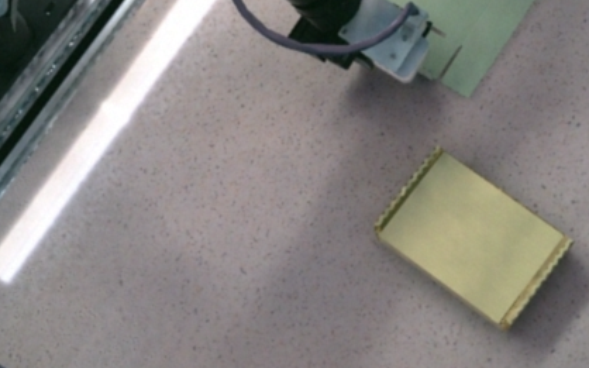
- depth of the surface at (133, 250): 1.27 m
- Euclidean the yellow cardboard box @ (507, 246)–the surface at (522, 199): 0.07 m
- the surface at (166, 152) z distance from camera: 1.29 m
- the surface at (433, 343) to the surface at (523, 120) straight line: 0.24 m
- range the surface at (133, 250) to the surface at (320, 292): 0.19 m
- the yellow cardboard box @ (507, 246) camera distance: 1.18 m
